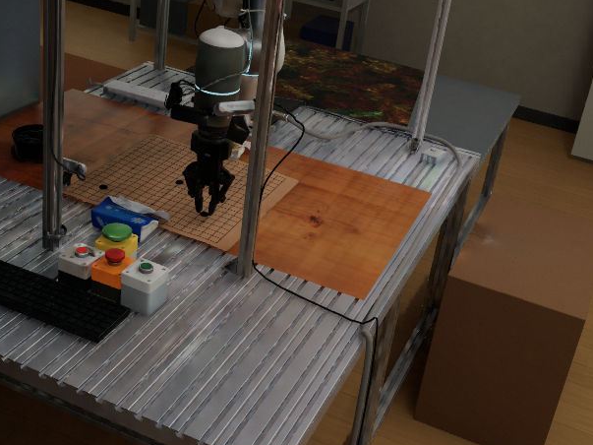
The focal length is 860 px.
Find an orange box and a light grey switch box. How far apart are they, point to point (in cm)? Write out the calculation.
Orange box: pixel (107, 282), depth ~ 172.7 cm
Light grey switch box: pixel (142, 280), depth ~ 168.4 cm
Gap in the image plane ~ 7.7 cm
Depth gap = 172.7 - 168.4 = 4.3 cm
Distance = sqrt(gap in the image plane**2 + depth gap**2) = sqrt(7.7**2 + 4.3**2) = 8.8 cm
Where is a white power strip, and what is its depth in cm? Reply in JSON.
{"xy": [154, 95], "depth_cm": 268.3}
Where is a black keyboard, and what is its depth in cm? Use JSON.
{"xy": [50, 299], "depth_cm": 168.1}
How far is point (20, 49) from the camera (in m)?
2.43
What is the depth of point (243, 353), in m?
1.65
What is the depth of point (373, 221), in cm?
218.6
